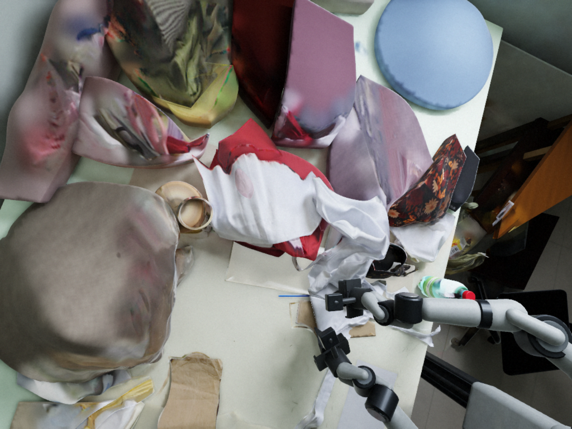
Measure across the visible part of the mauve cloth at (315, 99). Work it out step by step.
Actual span ≈ 38.4 cm
Opposite edges: (307, 148), (330, 12)
Span in pixels = sqrt((330 - 307)^2 + (148 - 12)^2) = 138 px
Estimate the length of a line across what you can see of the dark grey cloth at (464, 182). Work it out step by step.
Actual span ≈ 22.0 cm
Opposite edges: (457, 209), (473, 151)
Span in pixels = sqrt((473 - 457)^2 + (209 - 151)^2) = 60 px
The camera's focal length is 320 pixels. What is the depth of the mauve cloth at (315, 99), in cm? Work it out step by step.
Distance = focal length * actual span / span in pixels = 320 * 38.4 / 138 = 89.0 cm
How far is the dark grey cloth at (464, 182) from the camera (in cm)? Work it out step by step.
Distance = focal length * actual span / span in pixels = 320 * 22.0 / 60 = 117.3 cm
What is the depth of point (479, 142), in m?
2.012
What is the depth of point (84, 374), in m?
0.805
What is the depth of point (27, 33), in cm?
79.0
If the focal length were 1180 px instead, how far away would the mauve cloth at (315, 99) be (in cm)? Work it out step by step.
Distance = focal length * actual span / span in pixels = 1180 * 38.4 / 138 = 328.3 cm
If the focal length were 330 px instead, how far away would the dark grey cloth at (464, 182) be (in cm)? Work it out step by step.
Distance = focal length * actual span / span in pixels = 330 * 22.0 / 60 = 121.0 cm
